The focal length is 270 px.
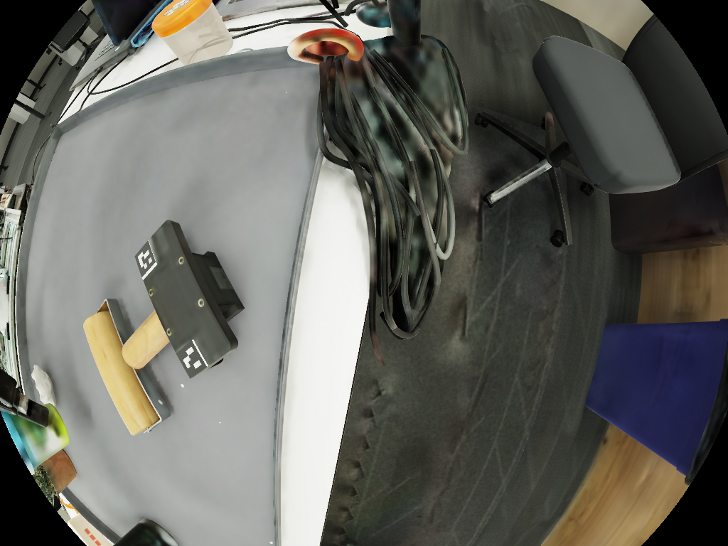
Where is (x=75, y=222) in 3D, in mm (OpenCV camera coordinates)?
(-392, -68, 206)

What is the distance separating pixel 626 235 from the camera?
802 mm

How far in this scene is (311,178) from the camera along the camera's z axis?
191 millimetres

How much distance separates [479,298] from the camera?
3.028ft

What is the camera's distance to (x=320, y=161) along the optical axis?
0.171 metres

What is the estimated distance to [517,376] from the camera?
893 millimetres

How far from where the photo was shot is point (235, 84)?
0.205 meters

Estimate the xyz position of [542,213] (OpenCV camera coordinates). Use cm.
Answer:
(74.8, -24.9, 93.6)

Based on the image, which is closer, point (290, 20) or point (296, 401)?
point (296, 401)

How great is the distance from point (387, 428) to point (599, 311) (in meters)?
1.085

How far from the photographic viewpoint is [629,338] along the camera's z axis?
0.700 meters

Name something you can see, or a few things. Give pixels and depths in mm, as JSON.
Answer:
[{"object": "cables", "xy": [400, 244], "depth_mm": 181}]

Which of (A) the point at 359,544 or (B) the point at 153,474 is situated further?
(A) the point at 359,544

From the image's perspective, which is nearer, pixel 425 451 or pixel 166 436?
pixel 166 436

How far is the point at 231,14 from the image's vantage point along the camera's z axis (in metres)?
0.212

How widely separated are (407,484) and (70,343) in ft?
3.922

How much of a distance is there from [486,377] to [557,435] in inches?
22.47

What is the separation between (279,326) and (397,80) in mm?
206
